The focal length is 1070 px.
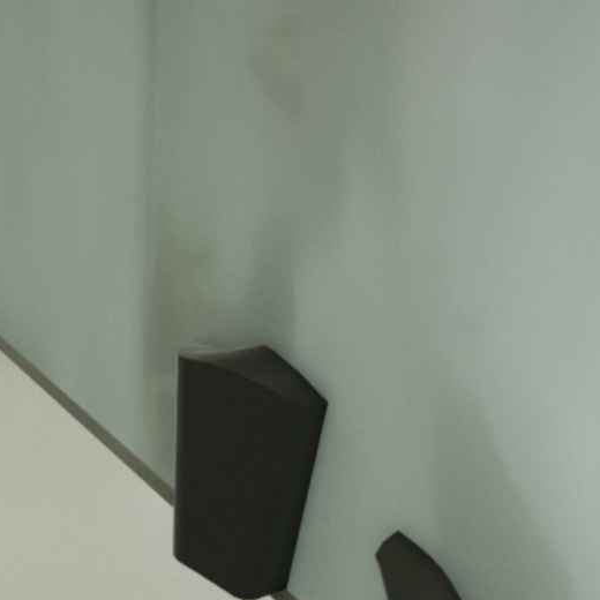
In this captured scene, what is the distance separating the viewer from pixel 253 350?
3.321ft

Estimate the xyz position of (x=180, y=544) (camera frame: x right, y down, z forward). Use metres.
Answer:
(-0.121, 0.247, 1.081)

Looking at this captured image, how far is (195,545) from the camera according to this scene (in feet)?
3.498

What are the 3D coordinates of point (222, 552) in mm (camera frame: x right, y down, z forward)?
(-76, 245, 1041)

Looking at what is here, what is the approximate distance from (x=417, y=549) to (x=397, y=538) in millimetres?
21

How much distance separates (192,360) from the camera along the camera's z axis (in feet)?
3.296

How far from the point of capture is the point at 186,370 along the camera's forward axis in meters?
1.014

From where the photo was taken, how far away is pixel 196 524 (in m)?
1.057

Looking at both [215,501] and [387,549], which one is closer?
[387,549]

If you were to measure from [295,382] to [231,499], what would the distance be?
0.138 metres

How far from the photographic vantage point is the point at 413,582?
0.866m

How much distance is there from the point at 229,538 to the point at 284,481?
9.7 centimetres

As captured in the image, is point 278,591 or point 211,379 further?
point 278,591

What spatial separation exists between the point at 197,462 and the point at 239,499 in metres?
0.059

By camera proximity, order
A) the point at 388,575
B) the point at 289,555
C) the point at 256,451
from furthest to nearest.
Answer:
the point at 289,555 > the point at 256,451 > the point at 388,575

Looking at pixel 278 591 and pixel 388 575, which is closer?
pixel 388 575

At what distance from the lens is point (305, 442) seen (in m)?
0.966

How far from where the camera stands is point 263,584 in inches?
40.82

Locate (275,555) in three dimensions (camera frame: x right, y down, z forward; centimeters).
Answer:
(-2.4, 24.5, 102.5)

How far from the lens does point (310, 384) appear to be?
97.3 centimetres

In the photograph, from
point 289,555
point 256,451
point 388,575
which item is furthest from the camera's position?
point 289,555

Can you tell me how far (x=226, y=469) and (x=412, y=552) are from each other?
20.8 cm

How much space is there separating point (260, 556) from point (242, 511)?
0.048 m
